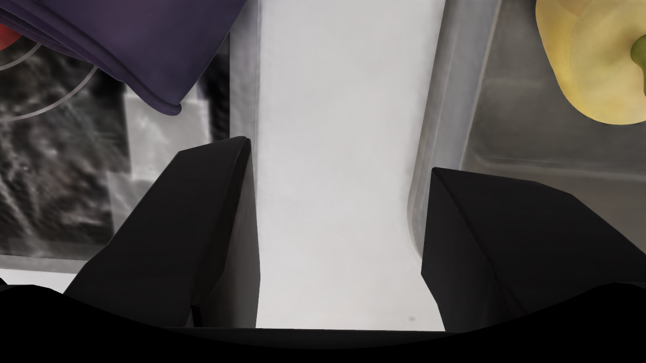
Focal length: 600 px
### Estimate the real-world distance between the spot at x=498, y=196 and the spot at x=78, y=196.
14.6 cm

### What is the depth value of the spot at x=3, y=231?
19.5 cm

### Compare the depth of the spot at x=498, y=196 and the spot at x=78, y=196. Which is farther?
The spot at x=78, y=196

